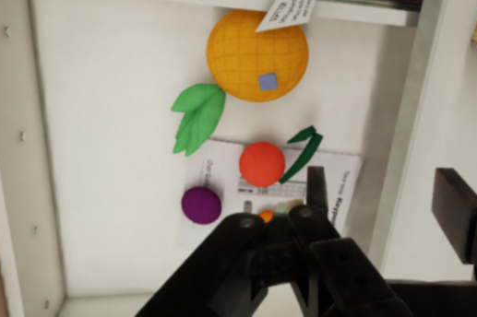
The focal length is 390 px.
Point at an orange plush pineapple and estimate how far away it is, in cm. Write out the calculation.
Position in the image: (266, 62)
Edges: (217, 23), (267, 101)
Size in the image = sqrt((267 - 217)**2 + (101 - 23)**2) = 93 px
Actual size ~ 8.5 cm
Depth = focal length * actual size / size in the image = 390 * 8.5 / 93 = 35.6 cm
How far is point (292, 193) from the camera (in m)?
0.491
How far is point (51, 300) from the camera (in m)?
0.440
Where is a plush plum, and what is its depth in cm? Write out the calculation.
Position in the image: (208, 209)
Edges: (186, 190), (216, 220)
Size in the image = sqrt((216 - 186)**2 + (220 - 190)**2) = 42 px
Actual size ~ 4.7 cm
Depth = focal length * actual size / size in the image = 390 * 4.7 / 42 = 43.6 cm
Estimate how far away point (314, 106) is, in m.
0.457
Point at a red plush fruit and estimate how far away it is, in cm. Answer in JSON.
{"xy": [269, 170], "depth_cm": 41.8}
